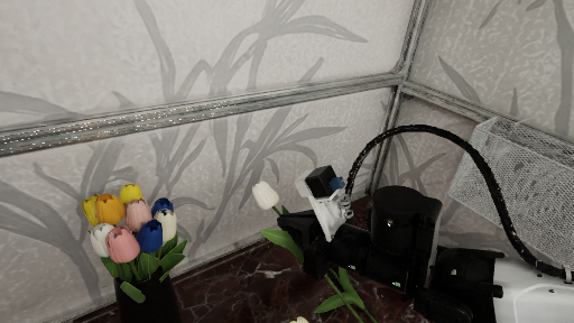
Question: In this picture, how far from the camera is the mesh basket at (x=484, y=123)? I need it in mm.
Answer: 650 mm or so.

Question: What's the length of the vector from the blue tulip at (x=151, y=228) to the pink tulip at (x=120, y=245)? I need it in mm.
Answer: Just about 55 mm.

Question: How much distance separates the camera from the pink tulip at (x=120, y=245)? I need it in mm.
Answer: Around 386 mm.

Question: closer to camera: the spot at pixel (x=470, y=305) or the white tulip at (x=267, y=197)?
Answer: The spot at pixel (x=470, y=305), I think.

Question: Estimate the camera's range to the blue tulip at (x=151, y=228). I need it in mm.
Answer: About 438 mm from the camera.

Question: How far away from the viewer does the spot at pixel (x=164, y=277) sit? I need it in mm.
Answer: It's about 482 mm away.

Question: Give me the depth of the spot at pixel (x=231, y=280). I need it in mm.
Answer: It's 716 mm away.

Question: Could you estimate how far the spot at pixel (x=250, y=280) is from the camera? I need it in mm.
Answer: The spot at pixel (x=250, y=280) sits about 720 mm away.

